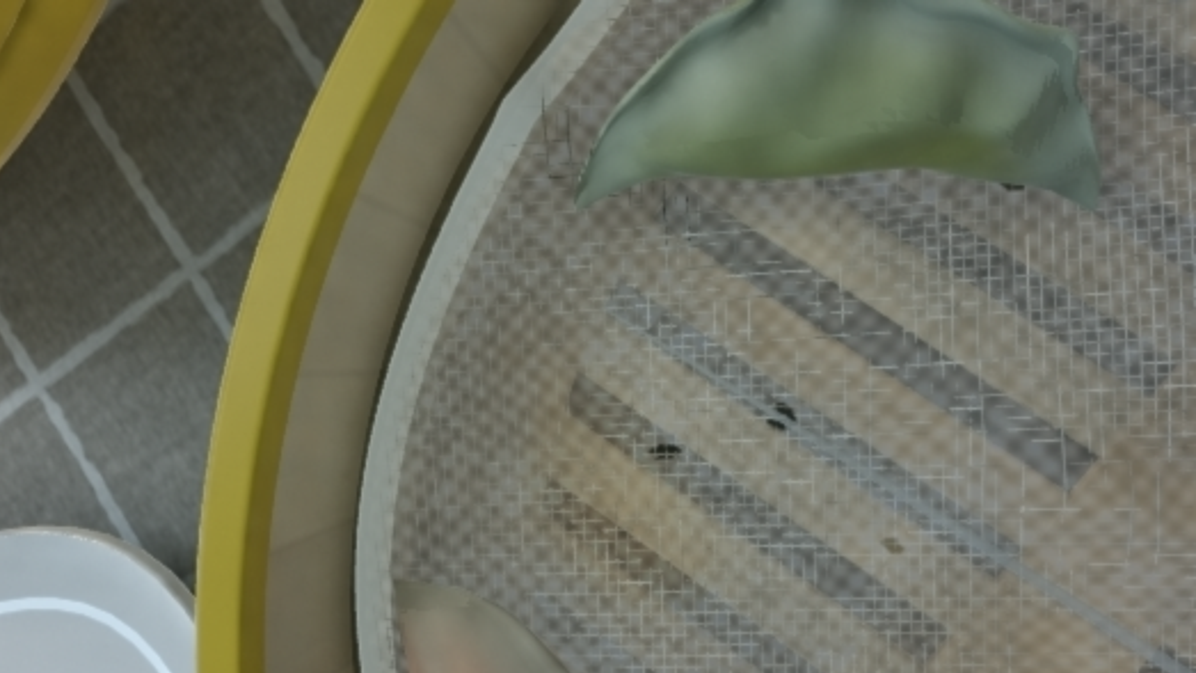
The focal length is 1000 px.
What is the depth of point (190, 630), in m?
0.165
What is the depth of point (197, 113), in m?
0.181
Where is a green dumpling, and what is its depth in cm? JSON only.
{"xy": [783, 111], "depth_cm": 10.4}
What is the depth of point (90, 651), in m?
0.181
